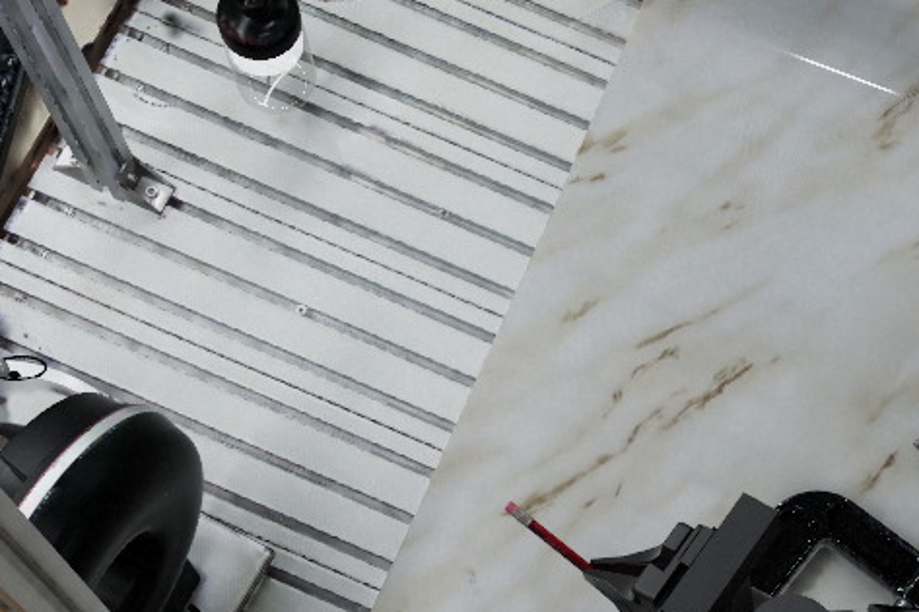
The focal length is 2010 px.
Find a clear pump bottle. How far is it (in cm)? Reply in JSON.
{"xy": [271, 78], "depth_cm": 155.8}
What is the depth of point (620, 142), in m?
1.635
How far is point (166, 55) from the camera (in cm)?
163.2
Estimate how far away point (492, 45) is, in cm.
165.3
